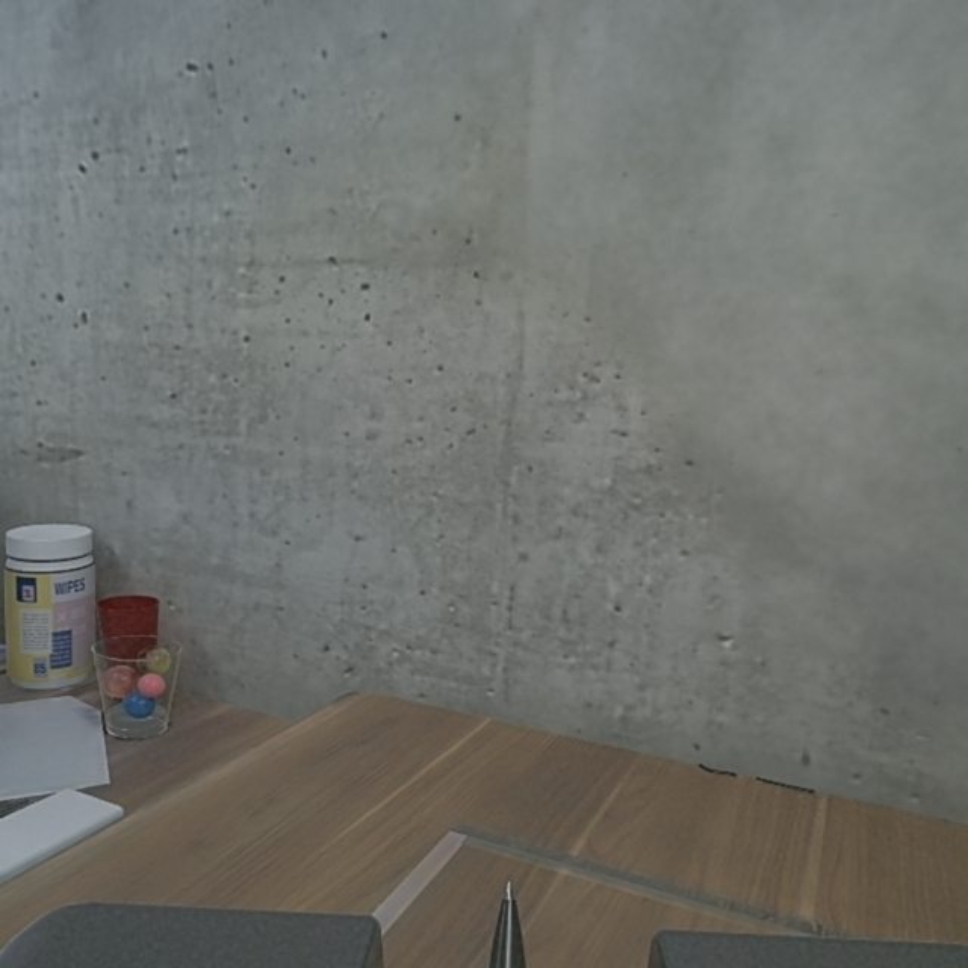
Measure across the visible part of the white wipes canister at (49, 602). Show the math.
True size ≈ 22.1 cm
Opposite edges: (49, 525), (49, 689)
Apparent size = 689 − 525 = 164 px
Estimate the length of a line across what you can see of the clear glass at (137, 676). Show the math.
True size ≈ 12.8 cm
Opposite edges: (137, 635), (137, 737)
Apparent size = 737 − 635 = 102 px
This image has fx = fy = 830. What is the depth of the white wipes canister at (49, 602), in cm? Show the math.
Distance from the camera = focal length × true size ÷ apparent size = 830 × 22.1 ÷ 164 = 111.8 cm
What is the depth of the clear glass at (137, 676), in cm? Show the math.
Distance from the camera = focal length × true size ÷ apparent size = 830 × 12.8 ÷ 102 = 104.2 cm
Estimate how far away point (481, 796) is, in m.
0.75
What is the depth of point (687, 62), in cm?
78.6
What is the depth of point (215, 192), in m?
1.04
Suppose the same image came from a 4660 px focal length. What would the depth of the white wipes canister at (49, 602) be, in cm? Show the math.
Distance from the camera = focal length × true size ÷ apparent size = 4660 × 22.1 ÷ 164 = 628.0 cm
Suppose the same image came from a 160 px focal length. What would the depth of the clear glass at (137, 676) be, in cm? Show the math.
Distance from the camera = focal length × true size ÷ apparent size = 160 × 12.8 ÷ 102 = 20.1 cm
